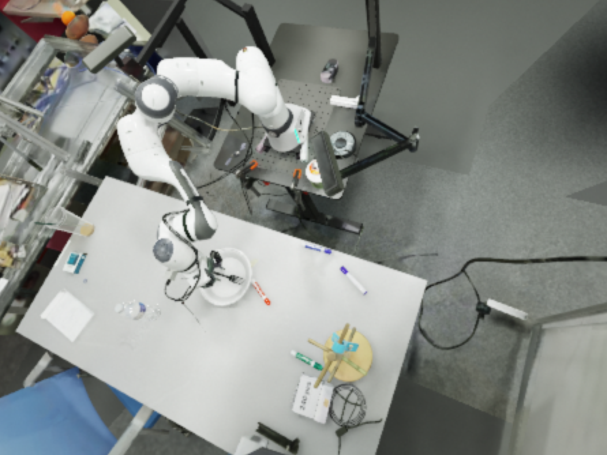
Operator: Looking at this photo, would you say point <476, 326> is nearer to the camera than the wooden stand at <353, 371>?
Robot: no
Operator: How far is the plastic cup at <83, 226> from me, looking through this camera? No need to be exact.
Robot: 1.6 metres
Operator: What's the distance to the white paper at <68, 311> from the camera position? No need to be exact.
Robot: 1.5 metres
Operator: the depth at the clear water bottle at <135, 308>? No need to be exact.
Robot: 1.3 metres
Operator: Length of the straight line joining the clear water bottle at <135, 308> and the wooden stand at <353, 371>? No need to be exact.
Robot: 0.8 metres
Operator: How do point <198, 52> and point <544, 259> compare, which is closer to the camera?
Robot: point <544, 259>
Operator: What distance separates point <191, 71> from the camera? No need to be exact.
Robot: 1.0 metres
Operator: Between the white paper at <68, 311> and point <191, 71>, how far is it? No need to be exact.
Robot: 1.1 metres
